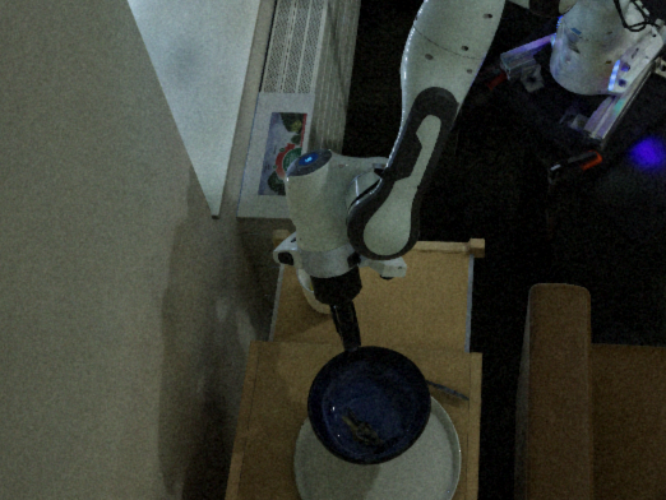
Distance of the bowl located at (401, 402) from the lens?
172 cm.

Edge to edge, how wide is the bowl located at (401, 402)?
19 cm.

